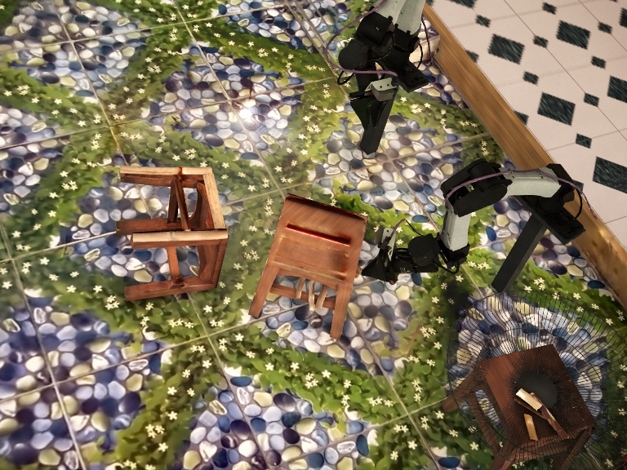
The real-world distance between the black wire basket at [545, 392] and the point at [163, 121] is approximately 1.42 m.
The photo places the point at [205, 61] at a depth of 2.92 m.
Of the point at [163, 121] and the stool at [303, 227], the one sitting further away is the point at [163, 121].
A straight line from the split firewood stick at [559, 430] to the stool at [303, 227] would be 0.79 m long.
